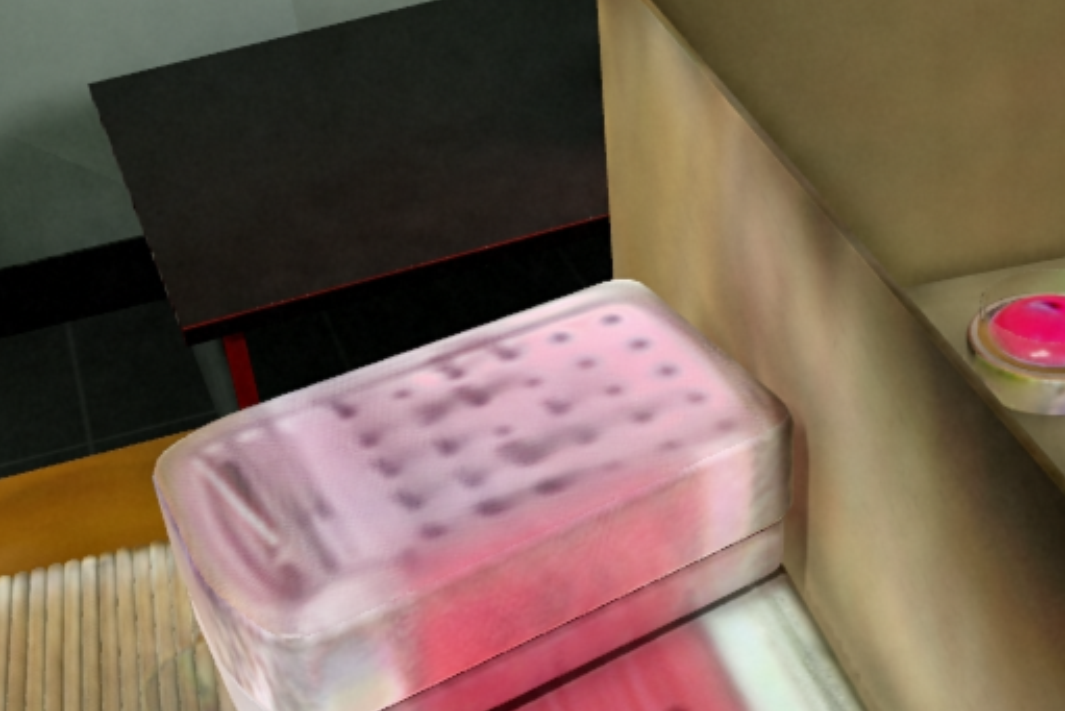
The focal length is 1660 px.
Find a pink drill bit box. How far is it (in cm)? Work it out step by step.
Location: (578, 424)
Opposite edges: (204, 636), (752, 373)
Span in the image = √((752 - 204)² + (636 - 373)²) = 608 px
True span ≈ 11.0 cm
Distance = focal length × true span / span in the image = 1660 × 11.0 / 608 = 30.0 cm
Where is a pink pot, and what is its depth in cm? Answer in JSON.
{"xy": [1061, 317], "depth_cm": 39.5}
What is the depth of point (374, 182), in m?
1.561
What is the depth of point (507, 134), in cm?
160.5
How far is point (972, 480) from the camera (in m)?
0.232
